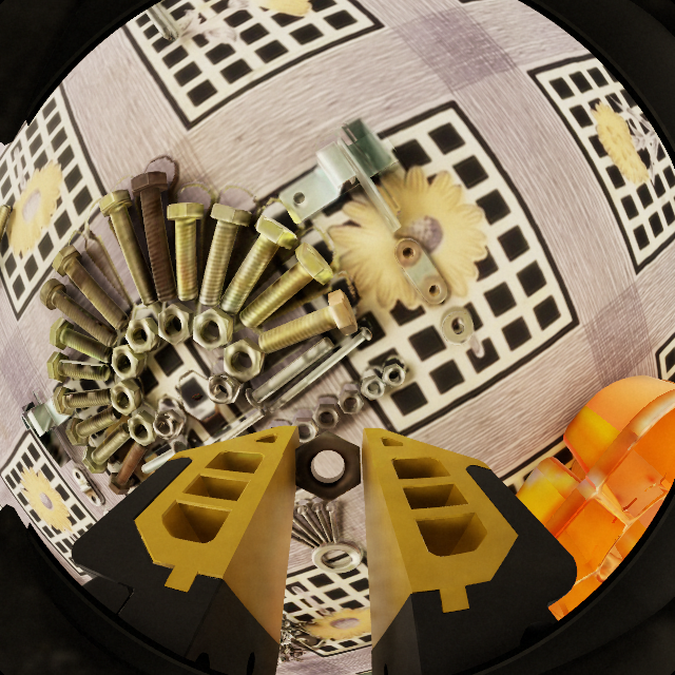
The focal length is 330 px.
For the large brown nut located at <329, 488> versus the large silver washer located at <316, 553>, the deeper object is the large silver washer.
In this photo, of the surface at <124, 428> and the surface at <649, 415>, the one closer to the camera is the surface at <649, 415>.
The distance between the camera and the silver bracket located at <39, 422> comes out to 5.8 in.
